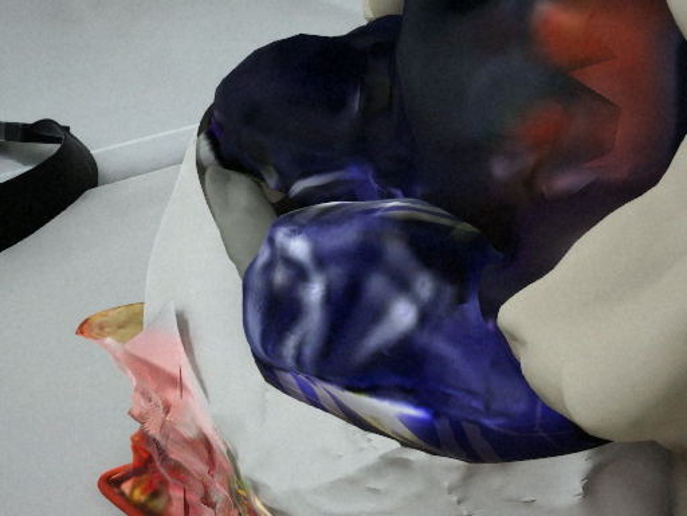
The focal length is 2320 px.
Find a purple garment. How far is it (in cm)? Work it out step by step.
Pixel: (361, 341)
Endpoints: (392, 436), (465, 222)
Size in pixels = √((465 − 392)² + (436 − 222)²) = 226 px
Actual size ≈ 7.3 cm
Depth = focal length × actual size / size in pixels = 2320 × 7.3 / 226 = 74.9 cm
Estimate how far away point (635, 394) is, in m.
0.652
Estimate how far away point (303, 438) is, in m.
0.731
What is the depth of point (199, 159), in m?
0.840
